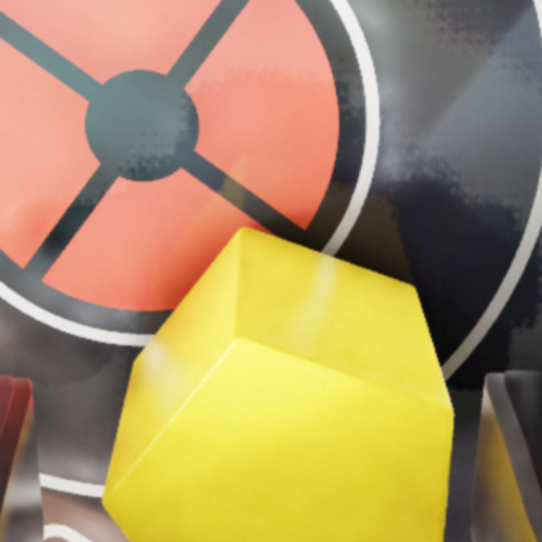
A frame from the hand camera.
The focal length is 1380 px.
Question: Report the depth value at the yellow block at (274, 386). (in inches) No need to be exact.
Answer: 6 in

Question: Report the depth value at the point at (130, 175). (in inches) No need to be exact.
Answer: 7 in

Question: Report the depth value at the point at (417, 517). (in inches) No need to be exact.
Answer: 6 in

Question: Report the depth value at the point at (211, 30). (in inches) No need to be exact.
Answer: 7 in

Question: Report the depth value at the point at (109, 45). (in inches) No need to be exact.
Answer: 7 in

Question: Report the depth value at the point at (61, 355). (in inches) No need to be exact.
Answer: 7 in

